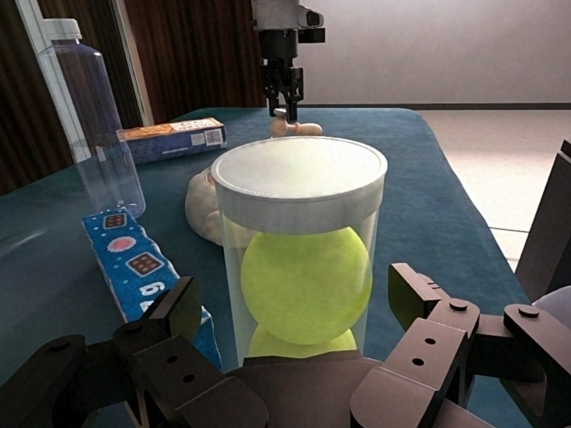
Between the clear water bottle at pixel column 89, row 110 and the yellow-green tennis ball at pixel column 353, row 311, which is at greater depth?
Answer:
The clear water bottle
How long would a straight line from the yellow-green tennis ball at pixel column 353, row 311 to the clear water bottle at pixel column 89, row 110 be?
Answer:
About 365 mm
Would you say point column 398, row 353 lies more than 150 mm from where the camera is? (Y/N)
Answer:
N
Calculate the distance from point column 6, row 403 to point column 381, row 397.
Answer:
About 82 mm
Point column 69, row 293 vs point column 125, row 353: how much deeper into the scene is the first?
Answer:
About 232 mm
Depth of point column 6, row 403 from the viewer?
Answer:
About 75 mm
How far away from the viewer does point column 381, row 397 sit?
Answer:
About 59 mm
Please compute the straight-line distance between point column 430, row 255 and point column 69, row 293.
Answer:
About 366 mm
